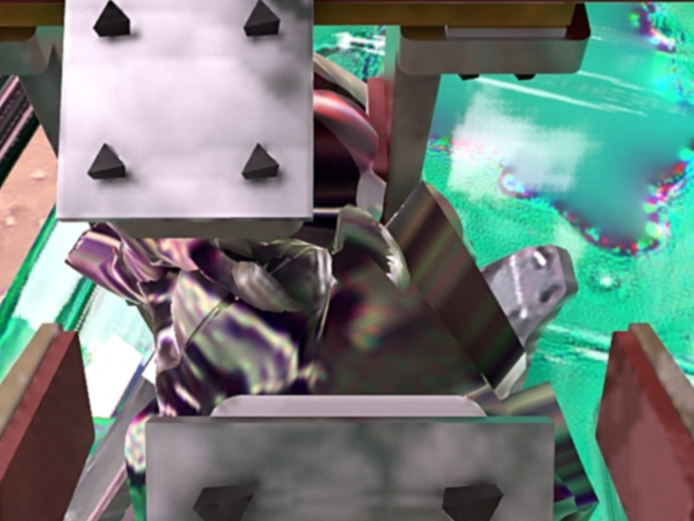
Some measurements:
Relative to the camera, the flat off-white quadrilateral at column 120, row 359 sits at a depth of 35.3 centimetres.
Pixel column 197, row 285 is at a depth of 12.8 centimetres.
Relative to the camera, pixel column 523, row 354 sits at a depth of 14.8 centimetres.
Of pixel column 554, row 310 and pixel column 22, row 477, the one in front from the camera's view is pixel column 22, row 477.
Seen from the camera, pixel column 577, row 3 lies at a depth of 12.6 centimetres.
